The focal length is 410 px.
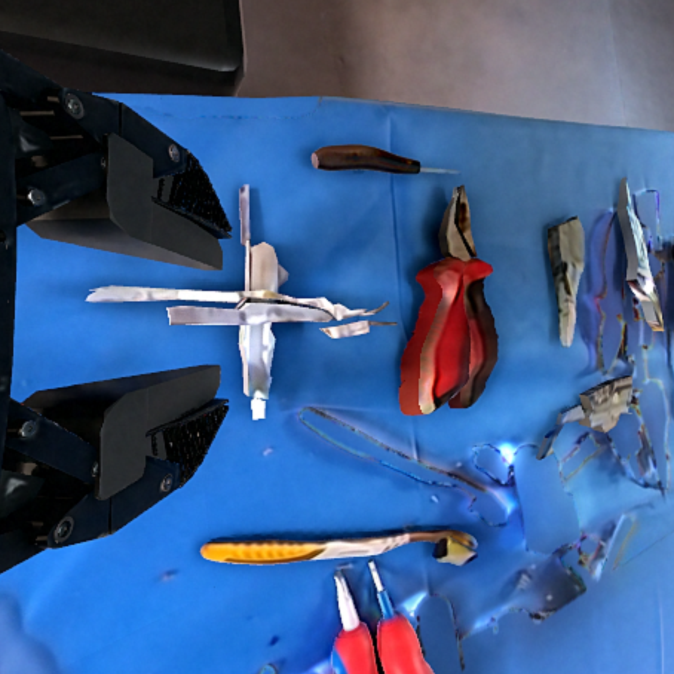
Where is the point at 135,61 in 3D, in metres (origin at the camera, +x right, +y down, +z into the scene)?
(-0.265, -0.375, 0.553)

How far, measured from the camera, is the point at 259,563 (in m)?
0.238

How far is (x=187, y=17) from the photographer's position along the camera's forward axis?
1.822 feet

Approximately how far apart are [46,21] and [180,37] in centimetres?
14.8

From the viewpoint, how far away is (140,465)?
0.131 meters

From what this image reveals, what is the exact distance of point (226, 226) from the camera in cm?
18.1

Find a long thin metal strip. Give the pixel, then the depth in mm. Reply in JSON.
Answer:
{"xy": [300, 313], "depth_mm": 216}

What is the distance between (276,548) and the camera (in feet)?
0.789

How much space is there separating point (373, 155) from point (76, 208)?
179 mm

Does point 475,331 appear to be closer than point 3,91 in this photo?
No

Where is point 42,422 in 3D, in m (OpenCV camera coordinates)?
(-0.063, 0.018, 0.098)

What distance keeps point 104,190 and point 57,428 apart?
6.0 cm

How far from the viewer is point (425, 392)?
273 millimetres

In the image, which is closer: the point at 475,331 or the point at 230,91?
the point at 475,331

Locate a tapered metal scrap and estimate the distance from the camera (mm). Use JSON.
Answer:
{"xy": [566, 248], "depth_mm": 325}

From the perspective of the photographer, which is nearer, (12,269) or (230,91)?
(12,269)

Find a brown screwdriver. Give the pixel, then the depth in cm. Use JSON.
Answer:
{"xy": [394, 165], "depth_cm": 25.4}

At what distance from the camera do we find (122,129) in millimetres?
117

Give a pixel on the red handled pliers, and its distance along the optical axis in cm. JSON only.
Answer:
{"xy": [465, 342], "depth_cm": 28.0}

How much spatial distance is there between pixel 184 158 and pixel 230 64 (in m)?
0.565

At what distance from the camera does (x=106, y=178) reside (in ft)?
0.365
